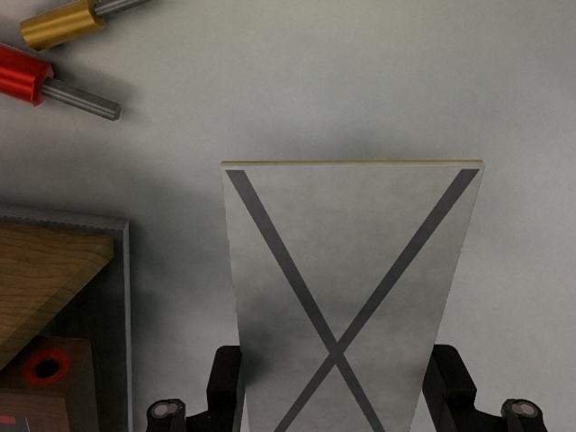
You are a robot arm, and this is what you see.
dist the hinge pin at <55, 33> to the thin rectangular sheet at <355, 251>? 0.12 meters
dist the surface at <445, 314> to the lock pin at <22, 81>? 0.23 meters
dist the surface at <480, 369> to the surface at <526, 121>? 0.17 meters
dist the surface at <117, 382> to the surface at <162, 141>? 0.16 meters
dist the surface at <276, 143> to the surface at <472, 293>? 0.14 meters
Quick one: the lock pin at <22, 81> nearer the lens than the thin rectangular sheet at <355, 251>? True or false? false
